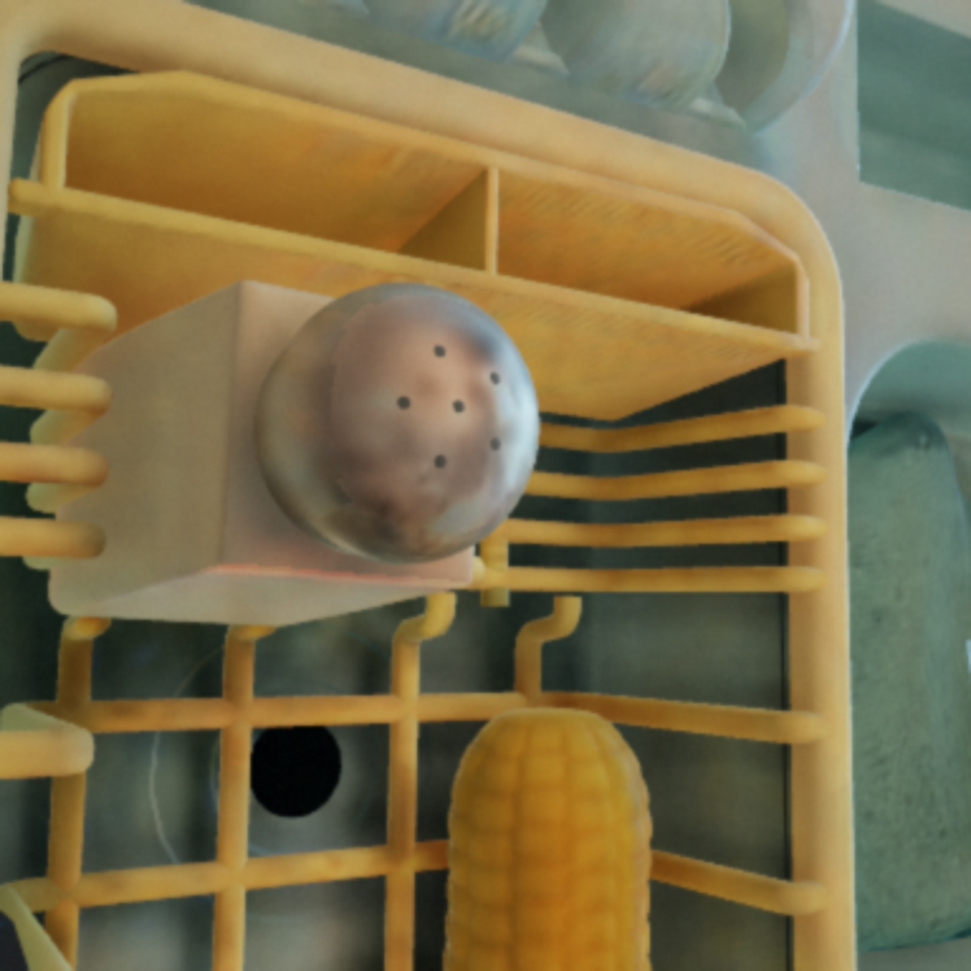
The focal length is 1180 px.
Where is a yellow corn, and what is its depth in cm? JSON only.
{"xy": [555, 855], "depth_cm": 17.2}
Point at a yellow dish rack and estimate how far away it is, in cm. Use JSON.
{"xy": [532, 223], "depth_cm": 16.7}
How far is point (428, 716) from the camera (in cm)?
19.8
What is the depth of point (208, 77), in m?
0.13
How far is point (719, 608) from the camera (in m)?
0.20
